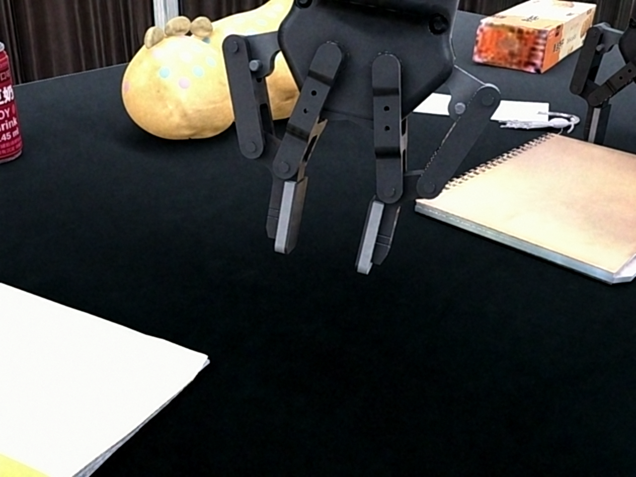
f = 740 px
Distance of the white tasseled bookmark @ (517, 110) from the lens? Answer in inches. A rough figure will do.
30 inches
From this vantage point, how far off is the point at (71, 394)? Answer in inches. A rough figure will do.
13 inches
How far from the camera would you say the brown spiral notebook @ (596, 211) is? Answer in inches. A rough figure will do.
20 inches
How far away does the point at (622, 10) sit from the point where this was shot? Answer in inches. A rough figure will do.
55 inches
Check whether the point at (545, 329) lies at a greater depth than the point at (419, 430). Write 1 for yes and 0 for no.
1
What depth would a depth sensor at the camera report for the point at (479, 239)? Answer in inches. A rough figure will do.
20 inches
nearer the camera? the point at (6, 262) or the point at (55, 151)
the point at (6, 262)
